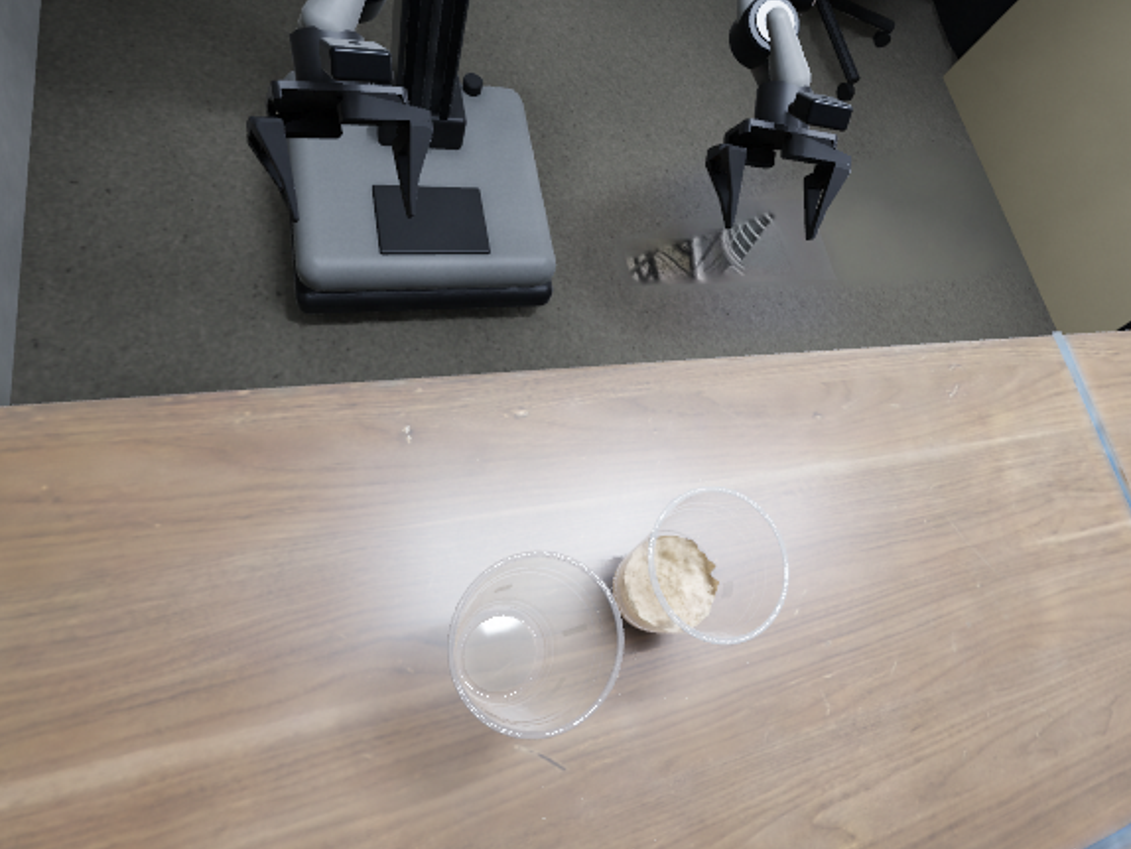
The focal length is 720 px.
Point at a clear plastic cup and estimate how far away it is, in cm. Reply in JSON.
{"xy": [576, 647], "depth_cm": 44.7}
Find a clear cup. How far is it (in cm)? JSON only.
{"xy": [745, 609], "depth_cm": 46.5}
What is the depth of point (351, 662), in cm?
45.5
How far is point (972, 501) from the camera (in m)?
0.69
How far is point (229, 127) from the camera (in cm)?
149.8
